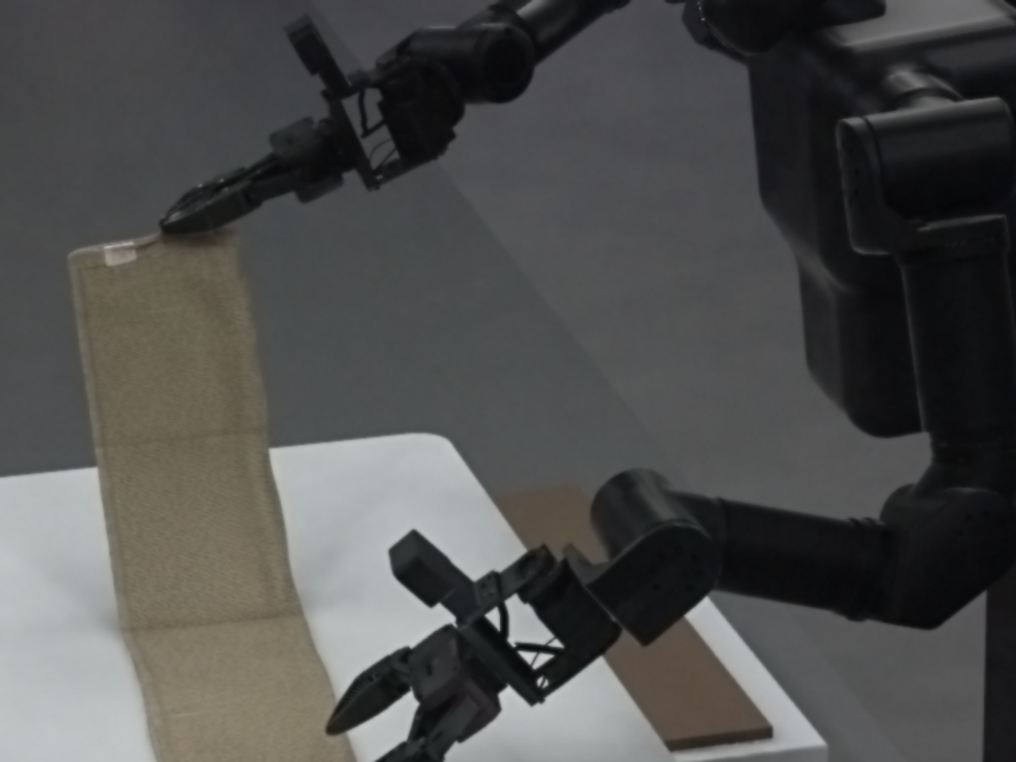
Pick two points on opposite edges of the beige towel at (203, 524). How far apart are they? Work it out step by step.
Physical size ≈ 16.8 cm
Edge pixels: (108, 546), (281, 506)
Size in the image = sqrt((281 - 108)^2 + (546 - 506)^2) = 178 px
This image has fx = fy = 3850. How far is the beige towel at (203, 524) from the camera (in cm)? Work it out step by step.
Distance = focal length * physical size / size in the image = 3850 * 16.8 / 178 = 363.4 cm
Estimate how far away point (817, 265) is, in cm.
330.3
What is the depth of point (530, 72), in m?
3.67
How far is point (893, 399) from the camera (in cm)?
332.8
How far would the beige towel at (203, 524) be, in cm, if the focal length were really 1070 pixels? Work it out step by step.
Distance = focal length * physical size / size in the image = 1070 * 16.8 / 178 = 101.0 cm
